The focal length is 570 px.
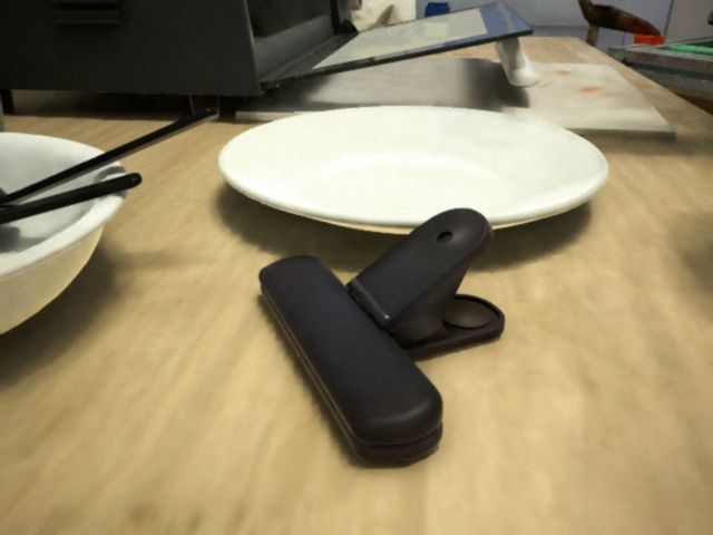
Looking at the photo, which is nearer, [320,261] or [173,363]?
[173,363]

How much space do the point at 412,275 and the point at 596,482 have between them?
64 mm

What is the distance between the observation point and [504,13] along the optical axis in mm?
455

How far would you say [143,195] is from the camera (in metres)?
0.272

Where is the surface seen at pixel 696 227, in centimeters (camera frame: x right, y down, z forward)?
(13.9, -1.6, 23.2)

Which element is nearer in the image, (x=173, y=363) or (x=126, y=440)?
(x=126, y=440)

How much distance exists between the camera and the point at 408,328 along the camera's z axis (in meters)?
0.150

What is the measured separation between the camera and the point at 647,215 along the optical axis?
9.61 inches

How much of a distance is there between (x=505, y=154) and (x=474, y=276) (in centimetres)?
12.3

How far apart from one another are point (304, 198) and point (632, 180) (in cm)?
16.4

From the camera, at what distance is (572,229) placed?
23.3cm

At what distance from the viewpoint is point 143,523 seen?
0.112 m

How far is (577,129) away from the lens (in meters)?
0.353

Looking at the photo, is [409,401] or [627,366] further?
[627,366]

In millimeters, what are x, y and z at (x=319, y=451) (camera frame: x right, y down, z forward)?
(-8, 42, 128)

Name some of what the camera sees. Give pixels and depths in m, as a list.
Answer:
- black clip (360, 359): 0.137 m
- black scoop (9, 217): 0.171 m
- white plate (310, 165): 0.292 m

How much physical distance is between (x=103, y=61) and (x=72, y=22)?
28 mm

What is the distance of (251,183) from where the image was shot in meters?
0.236
